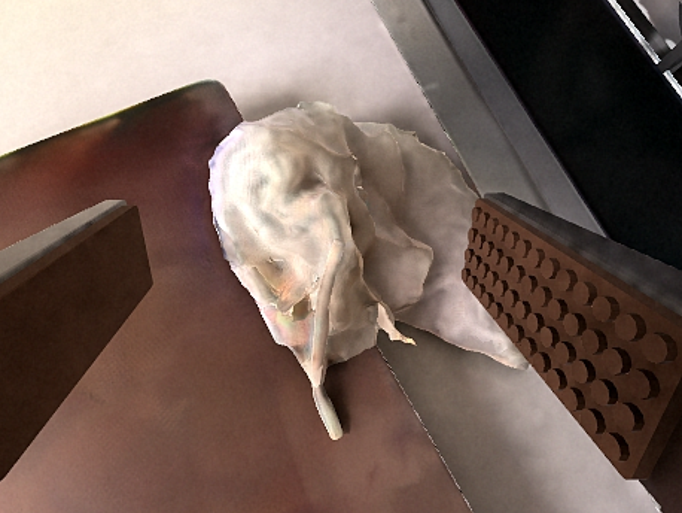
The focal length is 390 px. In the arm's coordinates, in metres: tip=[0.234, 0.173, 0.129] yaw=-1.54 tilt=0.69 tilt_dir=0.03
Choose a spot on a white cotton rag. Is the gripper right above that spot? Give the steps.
White cotton rag: pixel (375, 258)
Going straight down, the gripper lands at: (305, 259)
Offset right in the picture ≈ 0.027 m
Offset up in the picture ≈ 0.007 m
Picture right, in the arm's axes = (cos(yaw), sin(yaw)) = (cos(-1.54), sin(-1.54)) = (0.031, -1.000)
Picture up, in the arm's axes = (-sin(yaw), cos(yaw)) = (1.000, 0.031)
Move = offset right · picture right + offset up · picture up = 0.027 · (0.031, -1.000) + 0.007 · (1.000, 0.031) = (0.008, -0.027) m
Target = tip + move = (0.234, 0.173) + (0.008, -0.027) = (0.242, 0.146) m
Distance to move = √(0.008² + (-0.027)²) = 0.028 m
Lined up (within 0.02 m)? 0.028 ≥ 0.02, so no
